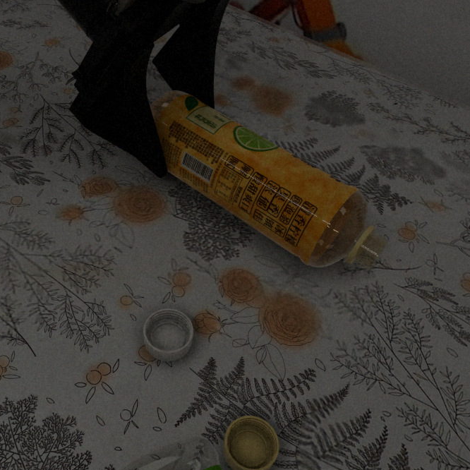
A grasp on the white bottle cap seen at (177,338) requires a jaw opening of about 32mm.
From where the picture was taken, the yellow bottle cap seen at (245,441) is about 285mm away.
Straight-line distance, the yellow bottle seen at (281,207) to the white bottle cap seen at (177,338): 113mm.
